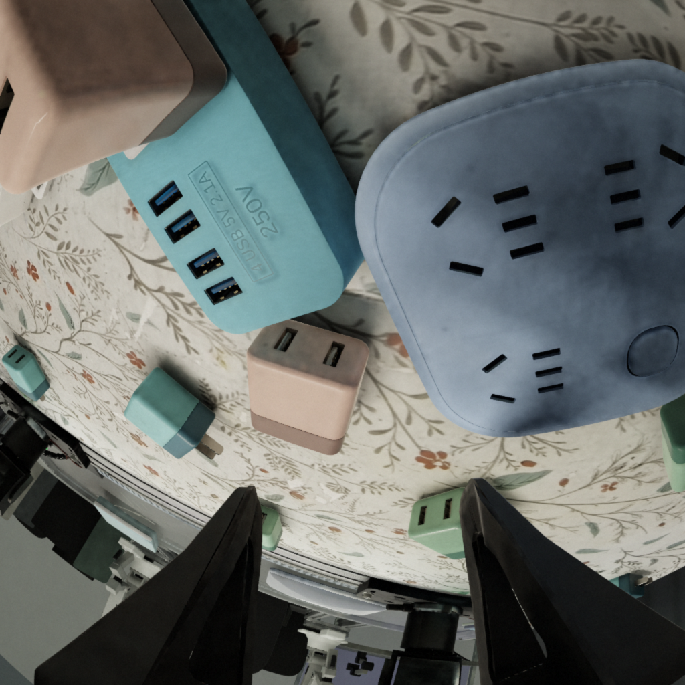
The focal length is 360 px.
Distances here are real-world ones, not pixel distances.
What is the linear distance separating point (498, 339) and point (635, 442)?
12.4cm

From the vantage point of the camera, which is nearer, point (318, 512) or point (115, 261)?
point (115, 261)

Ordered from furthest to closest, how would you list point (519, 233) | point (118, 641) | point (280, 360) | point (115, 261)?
point (115, 261) > point (280, 360) > point (519, 233) > point (118, 641)

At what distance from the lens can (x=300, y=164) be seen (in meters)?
0.07

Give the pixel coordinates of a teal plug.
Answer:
(160, 406)

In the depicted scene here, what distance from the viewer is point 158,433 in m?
0.18

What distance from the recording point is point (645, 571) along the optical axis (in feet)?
0.71

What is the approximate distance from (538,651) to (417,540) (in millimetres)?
120

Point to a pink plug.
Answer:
[303,406]

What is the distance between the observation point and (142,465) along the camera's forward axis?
315mm

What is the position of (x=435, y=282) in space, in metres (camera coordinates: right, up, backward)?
(0.021, 0.014, -0.078)

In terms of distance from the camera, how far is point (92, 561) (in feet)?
2.69

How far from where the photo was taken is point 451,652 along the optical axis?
0.946 ft

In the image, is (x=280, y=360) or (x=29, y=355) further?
(x=29, y=355)

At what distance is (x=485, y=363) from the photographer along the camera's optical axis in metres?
0.09

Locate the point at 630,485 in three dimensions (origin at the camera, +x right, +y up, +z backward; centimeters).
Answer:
(16.7, -8.3, -14.6)

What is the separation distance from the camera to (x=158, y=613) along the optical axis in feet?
0.15

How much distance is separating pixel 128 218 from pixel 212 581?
14.1 cm
